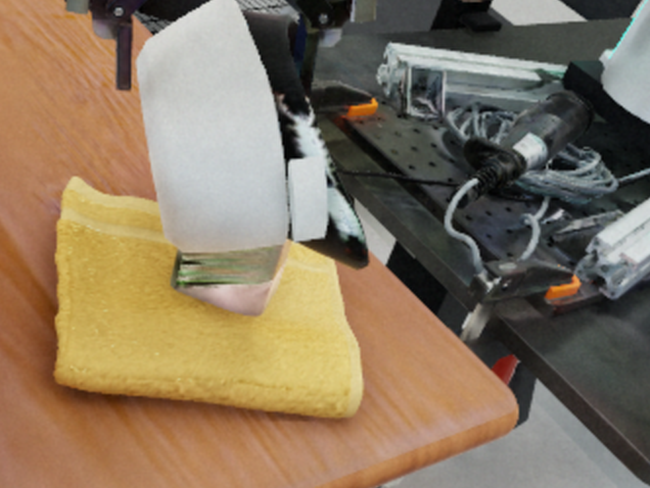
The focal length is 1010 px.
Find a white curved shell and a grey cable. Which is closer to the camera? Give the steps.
White curved shell: at (253, 173), depth ≈ 47.5 cm
Grey cable: at (568, 187), depth ≈ 87.6 cm
Comparison: 47.5 < 87.6
Closer: white curved shell
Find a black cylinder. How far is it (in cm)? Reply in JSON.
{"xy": [531, 144], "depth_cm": 90.6}
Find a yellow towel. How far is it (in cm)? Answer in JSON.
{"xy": [298, 373], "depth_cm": 56.6}
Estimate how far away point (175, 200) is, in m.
0.49
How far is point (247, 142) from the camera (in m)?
0.47
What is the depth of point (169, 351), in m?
0.56
